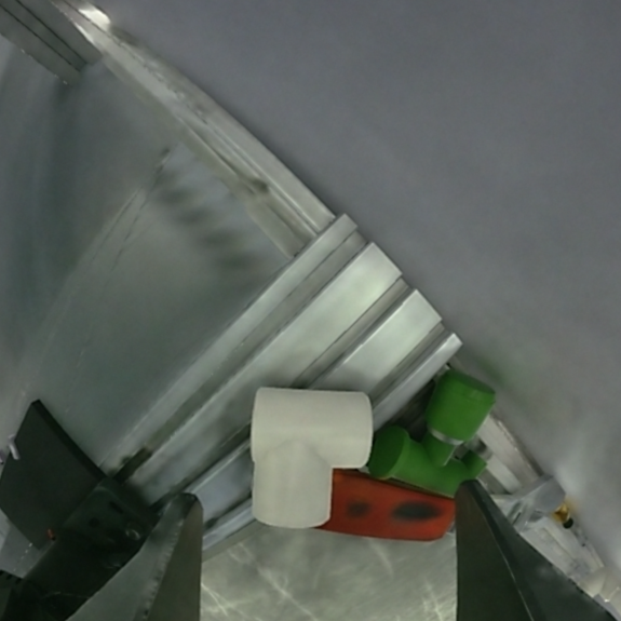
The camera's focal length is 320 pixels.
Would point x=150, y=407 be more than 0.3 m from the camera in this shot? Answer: no
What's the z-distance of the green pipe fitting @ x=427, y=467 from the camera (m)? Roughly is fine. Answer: 0.14 m
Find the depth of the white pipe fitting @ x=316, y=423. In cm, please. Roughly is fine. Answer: 12 cm
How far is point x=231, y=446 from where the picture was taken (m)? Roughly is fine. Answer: 0.16 m
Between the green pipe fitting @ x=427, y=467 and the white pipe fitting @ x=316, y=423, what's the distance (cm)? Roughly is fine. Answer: 8 cm
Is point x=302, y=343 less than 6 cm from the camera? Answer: no
